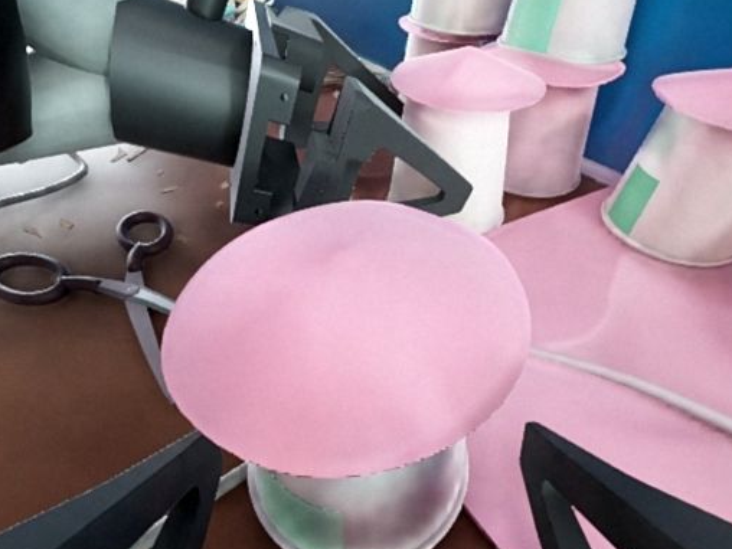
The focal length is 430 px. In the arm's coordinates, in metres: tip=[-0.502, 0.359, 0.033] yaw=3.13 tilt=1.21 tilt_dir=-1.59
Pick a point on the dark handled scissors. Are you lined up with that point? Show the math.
Dark handled scissors: at (147, 298)
Where the gripper would land, going straight down: (371, 496)
Error right in the image: about -0.098 m
Error up in the image: about 0.084 m
Image right, in the arm's axes = (cos(yaw), sin(yaw)) = (cos(3.13), sin(3.13)) = (-1.000, 0.012)
Image up, in the arm's axes = (-sin(yaw), cos(yaw)) = (-0.012, -1.000)
Move = error right * image right + error up * image up = -0.098 * (-1.000, 0.012) + 0.084 * (-0.012, -1.000) = (0.097, -0.085) m
Target = tip + move = (-0.502, 0.359) + (0.097, -0.085) = (-0.405, 0.274) m
Length of the move = sqrt(0.097^2 + (-0.085)^2) = 0.129 m
Lined up (within 0.02 m)? 0.129 >= 0.02, so no
